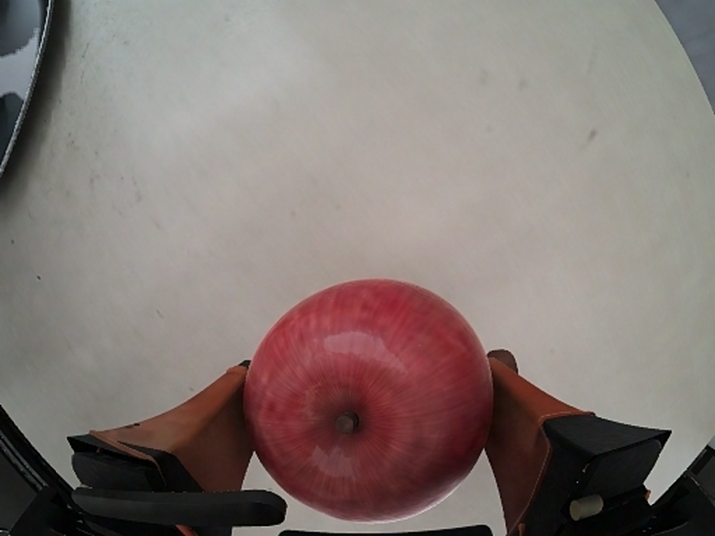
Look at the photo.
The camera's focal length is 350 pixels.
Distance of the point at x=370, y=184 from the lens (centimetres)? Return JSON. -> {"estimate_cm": 17.7}
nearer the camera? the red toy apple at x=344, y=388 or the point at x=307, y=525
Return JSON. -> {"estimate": "red toy apple at x=344, y=388"}
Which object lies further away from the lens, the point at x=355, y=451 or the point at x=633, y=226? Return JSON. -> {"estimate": "point at x=633, y=226"}
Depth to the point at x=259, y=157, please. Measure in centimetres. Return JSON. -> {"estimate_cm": 17.0}
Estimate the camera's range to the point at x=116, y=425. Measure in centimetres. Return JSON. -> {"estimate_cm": 19.3}
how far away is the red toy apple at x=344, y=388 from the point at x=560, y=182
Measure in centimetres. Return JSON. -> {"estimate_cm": 18.0}
